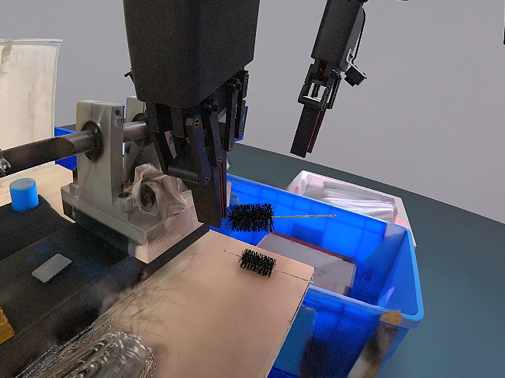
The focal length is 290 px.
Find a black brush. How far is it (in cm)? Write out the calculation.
Location: (233, 217)
Endpoints: (222, 217), (321, 217)
Size in pixels = 321 − 222 = 99 px
Physical size ≈ 8.5 cm
Distance from the camera = focal length × physical size / size in pixels = 290 × 8.5 / 99 = 24.9 cm
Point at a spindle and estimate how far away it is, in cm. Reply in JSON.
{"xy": [1, 162], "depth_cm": 12.7}
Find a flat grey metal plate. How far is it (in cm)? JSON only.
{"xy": [52, 269], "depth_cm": 19.2}
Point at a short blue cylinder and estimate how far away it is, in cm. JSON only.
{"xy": [22, 198], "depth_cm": 30.5}
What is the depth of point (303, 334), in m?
0.522
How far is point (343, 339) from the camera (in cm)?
49.7
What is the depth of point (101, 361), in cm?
15.7
